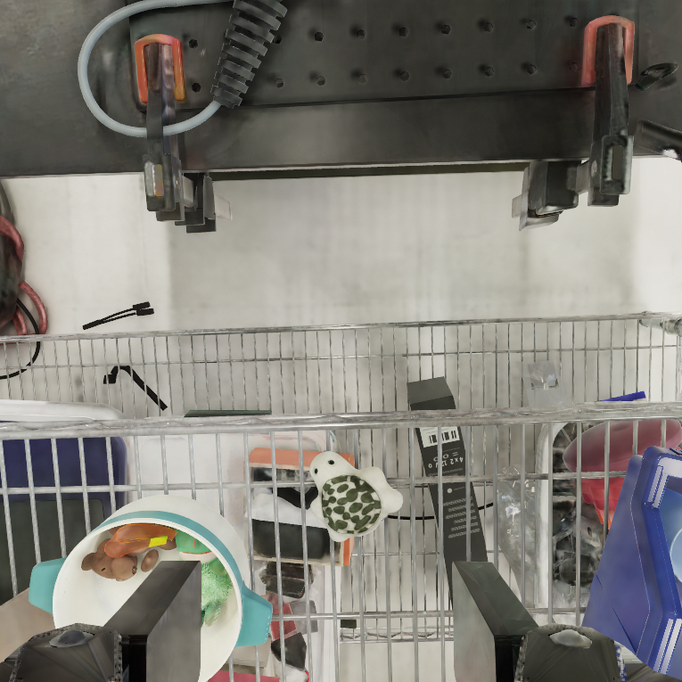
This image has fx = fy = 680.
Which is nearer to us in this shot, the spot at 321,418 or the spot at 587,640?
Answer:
the spot at 587,640
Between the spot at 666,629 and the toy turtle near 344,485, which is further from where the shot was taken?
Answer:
the toy turtle near 344,485
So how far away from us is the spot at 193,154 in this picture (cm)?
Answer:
43.2 cm
